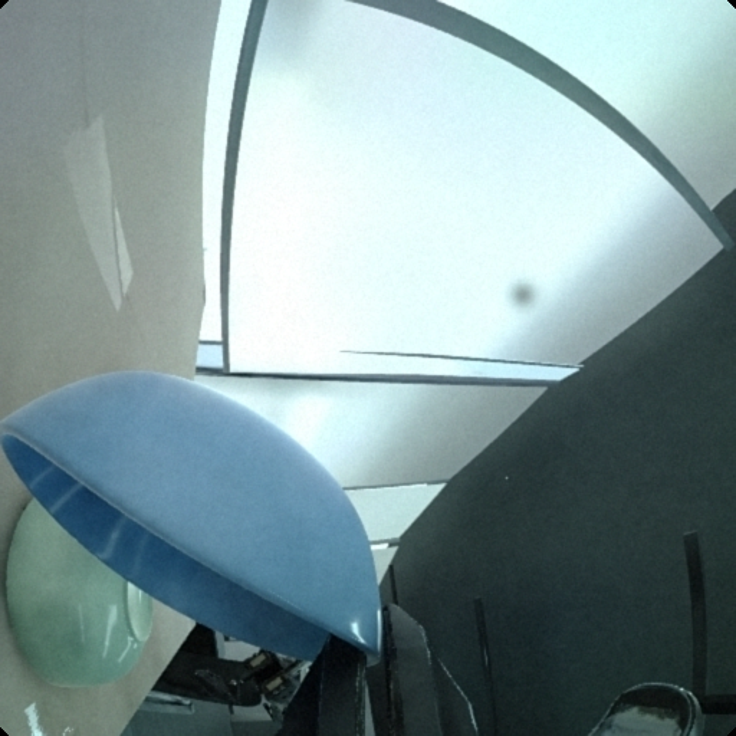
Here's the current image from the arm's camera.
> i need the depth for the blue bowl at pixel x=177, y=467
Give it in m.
0.052 metres
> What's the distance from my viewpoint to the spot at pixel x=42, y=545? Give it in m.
0.105 metres
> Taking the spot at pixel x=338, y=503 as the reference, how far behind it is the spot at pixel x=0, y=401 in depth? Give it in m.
0.026 metres
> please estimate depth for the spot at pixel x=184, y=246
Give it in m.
0.530 metres
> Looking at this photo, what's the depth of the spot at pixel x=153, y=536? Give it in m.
0.130 metres
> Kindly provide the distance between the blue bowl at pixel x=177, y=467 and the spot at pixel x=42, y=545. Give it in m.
0.155 metres
